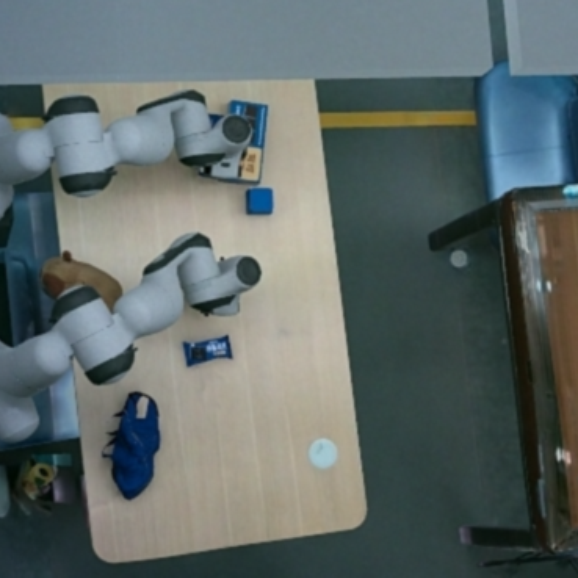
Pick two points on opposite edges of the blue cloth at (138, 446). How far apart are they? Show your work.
True size: about 11.7 cm
Endpoints: (109, 440), (156, 451)
Apparent size = sqrt((156 - 109)^2 + (451 - 440)^2) = 48 px
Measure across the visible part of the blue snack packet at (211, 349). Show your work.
True size: about 11.5 cm
Endpoints: (184, 354), (230, 346)
Apparent size = sqrt((230 - 184)^2 + (354 - 346)^2) = 47 px
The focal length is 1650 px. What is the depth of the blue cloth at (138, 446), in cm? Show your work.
Depth = focal length * true size / apparent size = 1650 * 11.7 / 48 = 402.2 cm
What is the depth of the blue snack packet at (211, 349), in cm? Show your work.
Depth = focal length * true size / apparent size = 1650 * 11.5 / 47 = 403.7 cm
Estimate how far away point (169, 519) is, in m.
4.076
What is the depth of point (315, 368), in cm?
422.9
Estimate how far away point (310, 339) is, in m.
4.235
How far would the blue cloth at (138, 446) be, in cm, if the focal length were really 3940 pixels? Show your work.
Depth = focal length * true size / apparent size = 3940 * 11.7 / 48 = 960.4 cm
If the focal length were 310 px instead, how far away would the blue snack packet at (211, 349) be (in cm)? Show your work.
Depth = focal length * true size / apparent size = 310 * 11.5 / 47 = 75.9 cm
